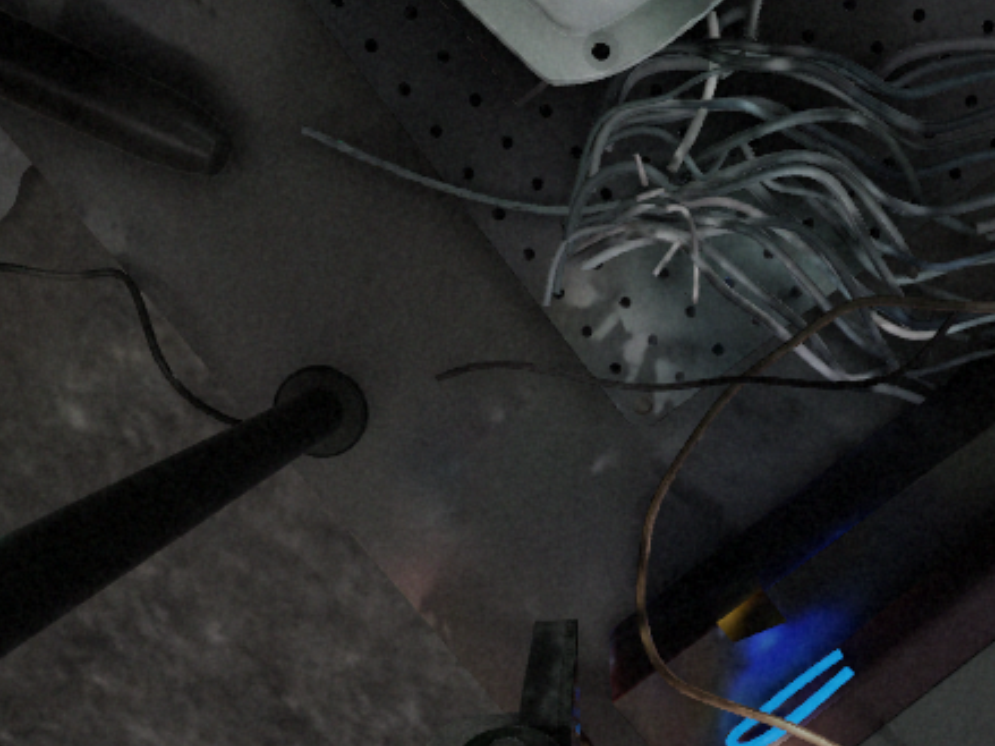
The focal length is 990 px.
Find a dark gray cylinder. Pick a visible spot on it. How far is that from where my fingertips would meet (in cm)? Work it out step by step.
Where the fingertips would meet: at (780, 651), depth ≈ 17.2 cm
Dark gray cylinder: at (177, 125), depth ≈ 48.0 cm
Forward = object depth - fingertip depth = 48.0 - 17.2 = 30.8 cm
Right of the fingertips ≈ -24.4 cm
Down from the fingertips ≈ -20.2 cm
Straight-line distance = √(forward² + right² + down²) = √(30.8² + (-24.4)² + (-20.2)²) = 44.2 cm
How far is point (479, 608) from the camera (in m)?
0.59
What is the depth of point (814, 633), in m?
0.50
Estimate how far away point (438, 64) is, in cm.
49.5
